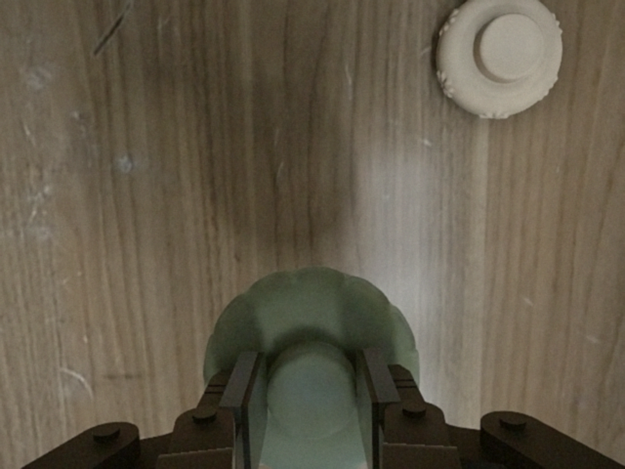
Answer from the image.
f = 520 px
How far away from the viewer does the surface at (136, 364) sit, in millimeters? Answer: 254 mm
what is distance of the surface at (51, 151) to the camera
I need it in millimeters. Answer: 241 mm
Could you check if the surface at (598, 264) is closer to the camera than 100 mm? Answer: no
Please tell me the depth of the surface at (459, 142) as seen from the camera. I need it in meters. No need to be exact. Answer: 0.24 m
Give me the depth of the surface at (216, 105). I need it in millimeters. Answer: 237 mm
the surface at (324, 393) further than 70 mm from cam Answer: yes
